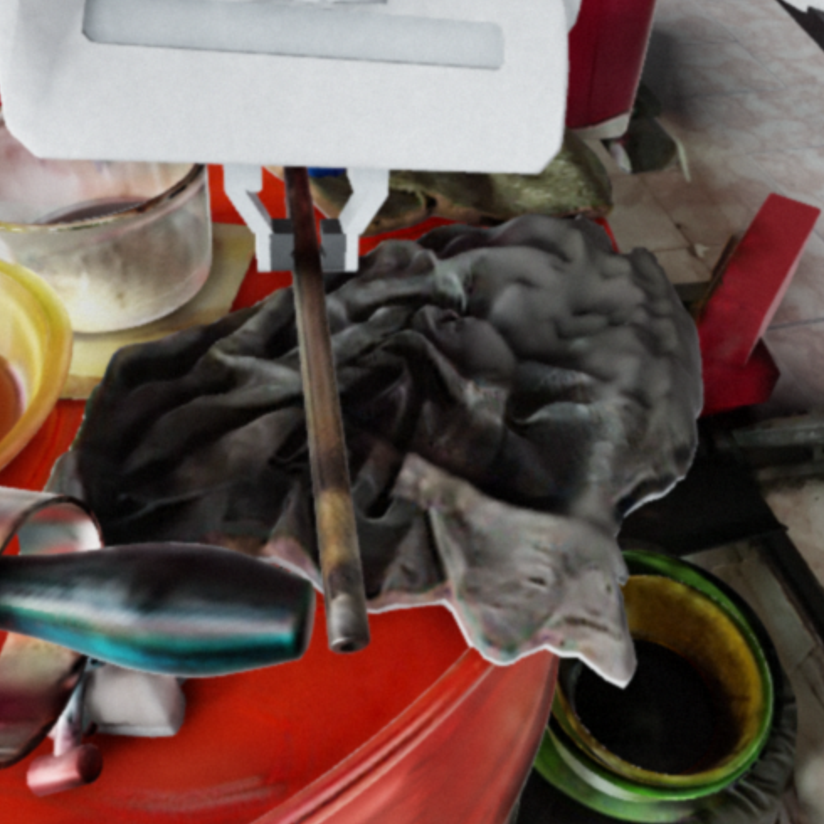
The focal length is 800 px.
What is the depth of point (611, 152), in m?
1.047
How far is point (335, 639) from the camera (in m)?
0.235
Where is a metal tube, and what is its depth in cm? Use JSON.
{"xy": [306, 301], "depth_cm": 31.9}
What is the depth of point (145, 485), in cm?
29.4
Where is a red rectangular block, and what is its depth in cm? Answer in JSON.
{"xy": [752, 281], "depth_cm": 144.9}
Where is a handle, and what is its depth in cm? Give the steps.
Pixel: (175, 612)
Endpoints: (137, 670), (153, 543)
Size in the image = √((153 - 137)² + (670 - 543)²) = 128 px
Real size ≈ 2.8 cm
Depth = focal length × real size / size in the image = 800 × 2.8 / 128 = 17.5 cm
